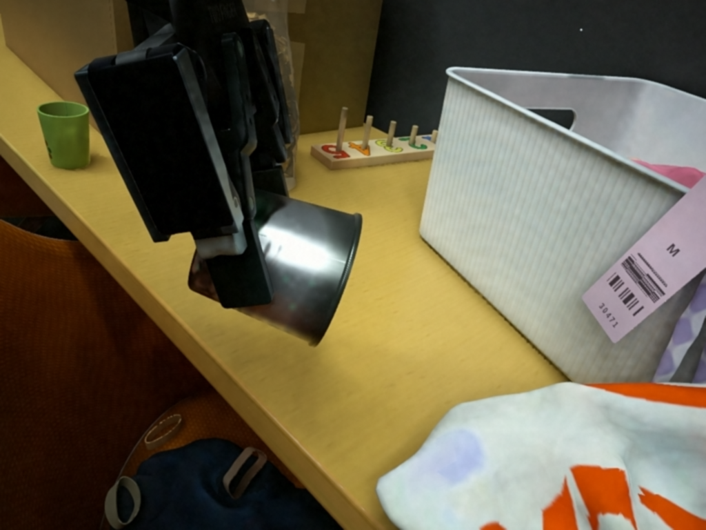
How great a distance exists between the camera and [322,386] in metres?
0.342

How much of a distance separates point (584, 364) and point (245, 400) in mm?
233

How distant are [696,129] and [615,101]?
8.5 centimetres

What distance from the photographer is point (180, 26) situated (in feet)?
0.548

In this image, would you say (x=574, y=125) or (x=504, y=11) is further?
(x=504, y=11)

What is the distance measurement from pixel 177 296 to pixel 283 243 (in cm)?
20.3

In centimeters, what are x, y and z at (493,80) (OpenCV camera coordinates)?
(13.0, -17.0, 48.6)

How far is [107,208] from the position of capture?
1.577ft

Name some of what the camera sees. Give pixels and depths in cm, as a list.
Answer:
- wooden toy board [374, 153]: 66.6 cm

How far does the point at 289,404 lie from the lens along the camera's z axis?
12.83 inches

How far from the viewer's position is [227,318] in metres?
0.382

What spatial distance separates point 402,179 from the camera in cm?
64.8

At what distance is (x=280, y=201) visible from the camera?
0.771ft

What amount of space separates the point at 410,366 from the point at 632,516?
0.168m

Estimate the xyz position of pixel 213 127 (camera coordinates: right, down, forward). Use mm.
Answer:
(-53, -53, 201)

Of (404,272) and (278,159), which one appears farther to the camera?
(404,272)

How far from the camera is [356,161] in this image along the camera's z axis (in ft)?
2.119

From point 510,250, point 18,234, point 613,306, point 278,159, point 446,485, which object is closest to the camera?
point 446,485
